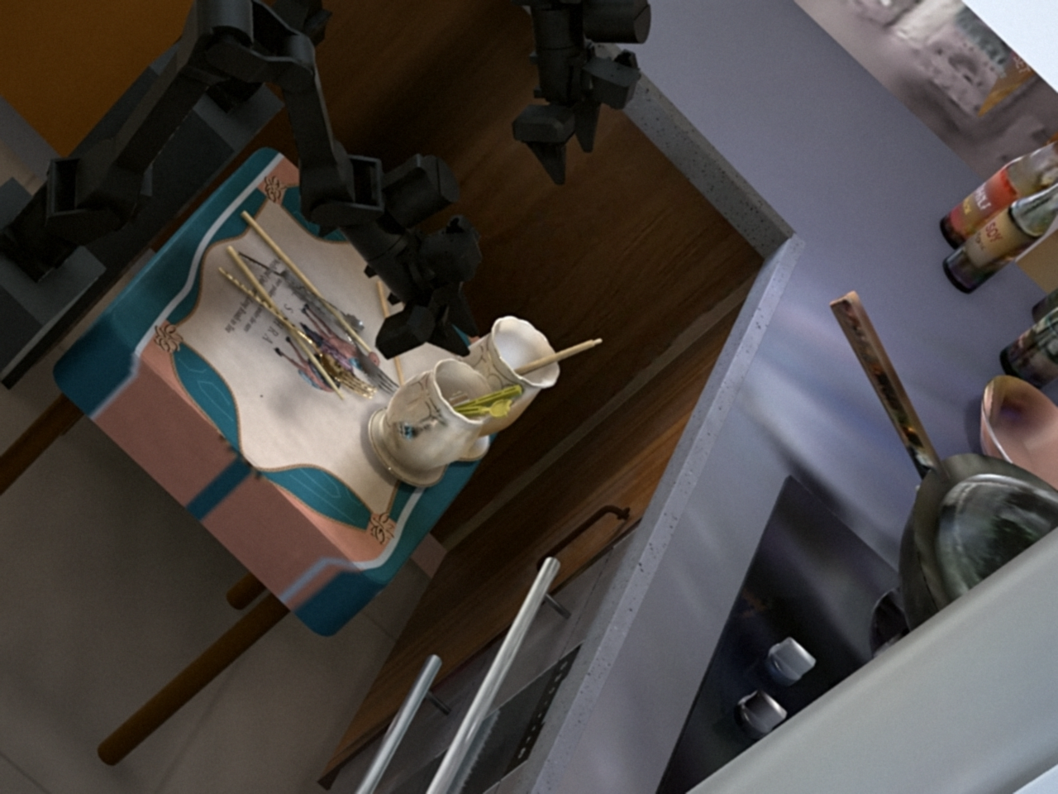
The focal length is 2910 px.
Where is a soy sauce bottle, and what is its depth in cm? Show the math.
Pixel: (1005, 246)
Opposite edges: (993, 219), (1020, 253)
Apparent size = sqrt((1020 - 993)^2 + (253 - 219)^2) = 43 px
Real size ≈ 5.5 cm
Depth = focal length * real size / apparent size = 2910 * 5.5 / 43 = 372.2 cm
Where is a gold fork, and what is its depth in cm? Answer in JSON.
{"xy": [334, 370], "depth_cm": 327.0}
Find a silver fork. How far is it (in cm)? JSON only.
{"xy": [369, 365], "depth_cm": 331.8}
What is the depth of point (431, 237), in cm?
309.2
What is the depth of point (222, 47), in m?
2.813
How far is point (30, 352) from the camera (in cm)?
364.4
